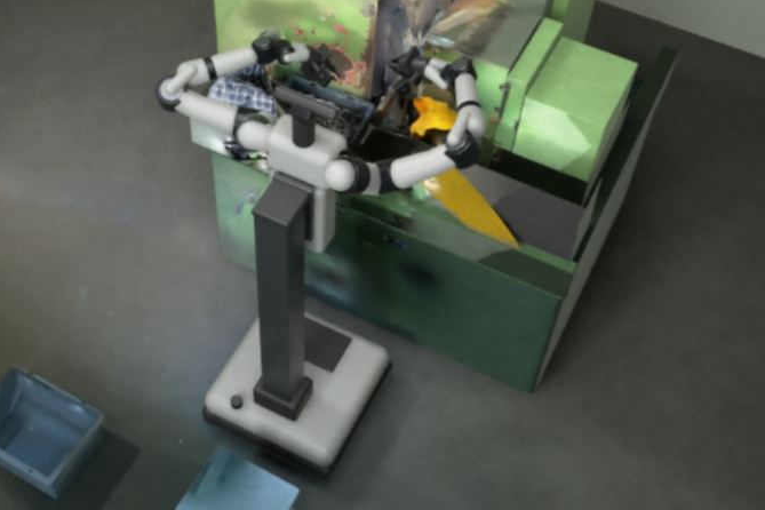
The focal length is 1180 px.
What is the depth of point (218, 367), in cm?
415.7
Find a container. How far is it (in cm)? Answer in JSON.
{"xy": [297, 80], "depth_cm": 371.0}
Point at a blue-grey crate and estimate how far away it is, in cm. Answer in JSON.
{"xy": [21, 444], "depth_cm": 395.7}
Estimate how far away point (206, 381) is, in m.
4.122
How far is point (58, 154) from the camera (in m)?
4.756
